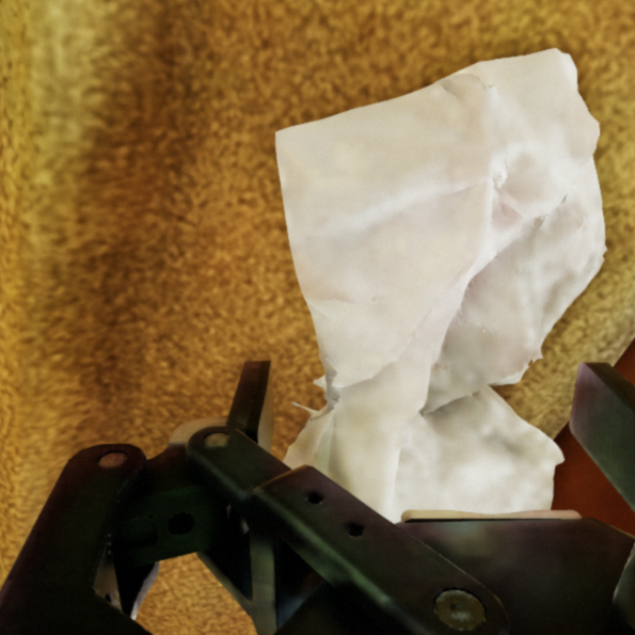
The range from the camera to the white napkin seen at [438, 301] is 12.3cm.
The spot at pixel [601, 532] has a depth from the camera of 9.0cm.
Between the spot at pixel [466, 156] and the spot at pixel [614, 449], the one that lies farther from the camera is the spot at pixel [614, 449].
The distance between the lens and the spot at pixel [410, 16] is 13.6cm.
The spot at pixel [570, 465] has a depth from the camera of 20.7cm.
The real-world distance between the white napkin seen at [438, 301] and the spot at pixel [614, 449] is approximately 5.8cm.
The range from the camera to the spot at pixel [329, 360] is 11.8cm.
